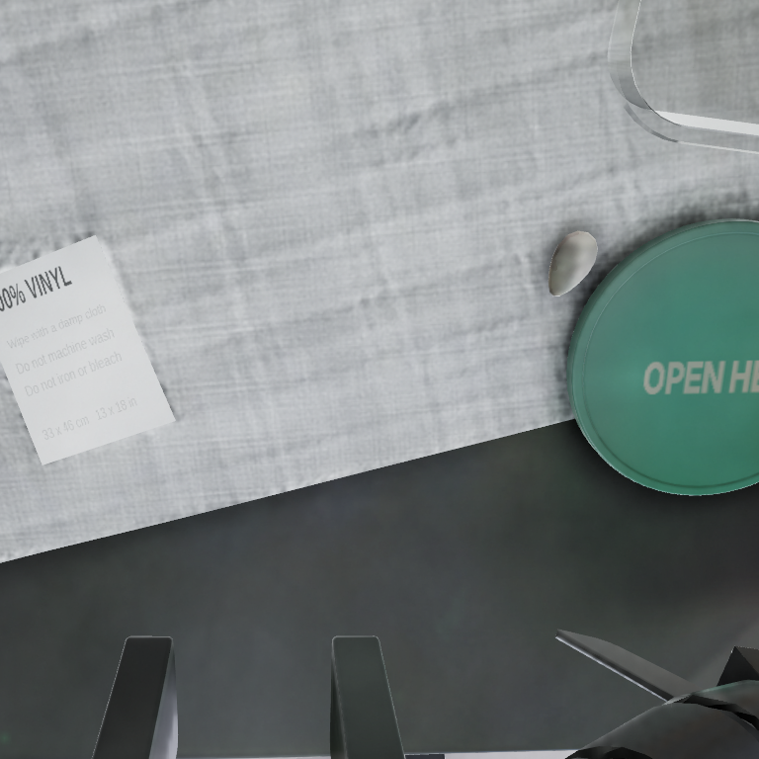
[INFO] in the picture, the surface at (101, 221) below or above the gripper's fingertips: above
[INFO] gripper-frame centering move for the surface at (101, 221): left 4.9 centimeters and up 5.2 centimeters
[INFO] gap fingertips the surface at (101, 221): 16.4 centimeters
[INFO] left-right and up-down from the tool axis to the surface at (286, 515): right 0.7 centimeters and down 4.6 centimeters
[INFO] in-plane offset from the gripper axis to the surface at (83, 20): left 5.0 centimeters and up 10.8 centimeters
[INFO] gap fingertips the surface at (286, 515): 15.5 centimeters
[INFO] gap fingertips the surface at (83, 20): 19.0 centimeters
